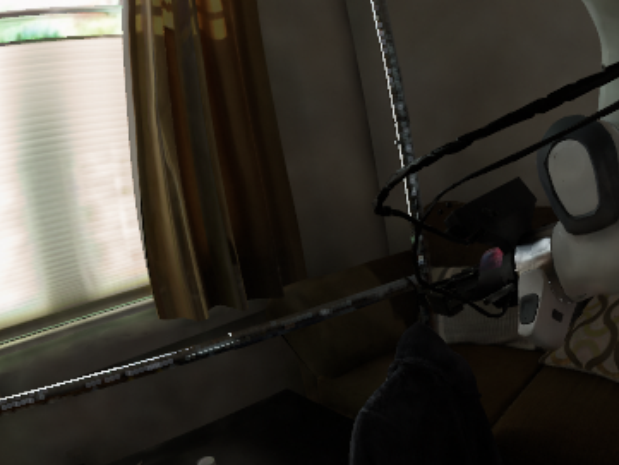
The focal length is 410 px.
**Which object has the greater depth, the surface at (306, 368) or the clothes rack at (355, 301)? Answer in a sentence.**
Between the surface at (306, 368) and the clothes rack at (355, 301), the more distant from the lens is the surface at (306, 368).

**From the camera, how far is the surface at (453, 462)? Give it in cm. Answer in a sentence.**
Measured from the camera, the surface at (453, 462) is 53 centimetres away.

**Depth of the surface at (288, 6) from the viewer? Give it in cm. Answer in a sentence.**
The picture puts the surface at (288, 6) at a depth of 176 centimetres.

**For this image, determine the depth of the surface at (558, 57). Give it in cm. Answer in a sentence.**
In this image, the depth of the surface at (558, 57) is roughly 133 centimetres.

